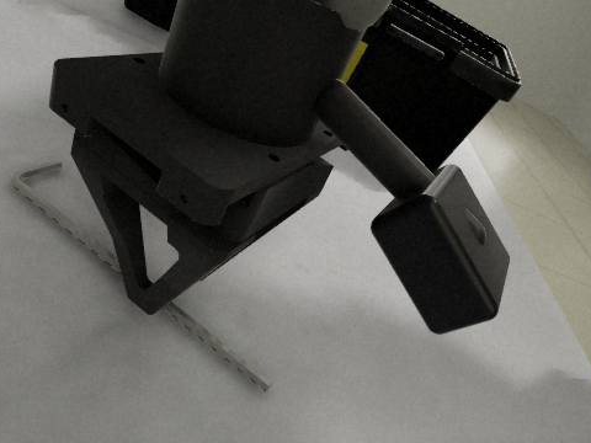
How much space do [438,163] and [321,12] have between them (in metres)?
0.343

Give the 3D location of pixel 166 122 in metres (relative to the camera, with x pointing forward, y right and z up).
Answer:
(0.136, -0.036, 0.028)

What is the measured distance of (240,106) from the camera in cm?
14.0

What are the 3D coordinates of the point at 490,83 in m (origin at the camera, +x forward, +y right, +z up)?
(0.382, 0.163, 0.116)

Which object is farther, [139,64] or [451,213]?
[139,64]

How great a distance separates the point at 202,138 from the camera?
137 millimetres

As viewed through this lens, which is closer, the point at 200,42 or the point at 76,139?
the point at 200,42

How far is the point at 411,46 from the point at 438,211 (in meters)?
0.318

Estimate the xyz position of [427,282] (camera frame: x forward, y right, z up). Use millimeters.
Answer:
(134, 39, -18)

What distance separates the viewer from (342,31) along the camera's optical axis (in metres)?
0.134

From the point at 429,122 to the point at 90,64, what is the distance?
340 millimetres

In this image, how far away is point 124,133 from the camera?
0.129m

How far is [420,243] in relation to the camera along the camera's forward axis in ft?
0.431

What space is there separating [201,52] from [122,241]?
86mm

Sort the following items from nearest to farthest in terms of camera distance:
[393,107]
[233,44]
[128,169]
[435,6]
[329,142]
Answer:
[233,44], [128,169], [329,142], [393,107], [435,6]

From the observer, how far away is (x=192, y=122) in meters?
0.142

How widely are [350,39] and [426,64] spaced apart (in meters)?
0.296

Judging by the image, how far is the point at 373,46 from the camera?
414 millimetres

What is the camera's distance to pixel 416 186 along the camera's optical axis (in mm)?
141

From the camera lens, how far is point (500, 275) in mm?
143

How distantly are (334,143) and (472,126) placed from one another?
0.922 feet

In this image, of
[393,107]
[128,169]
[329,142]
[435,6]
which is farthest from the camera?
[435,6]
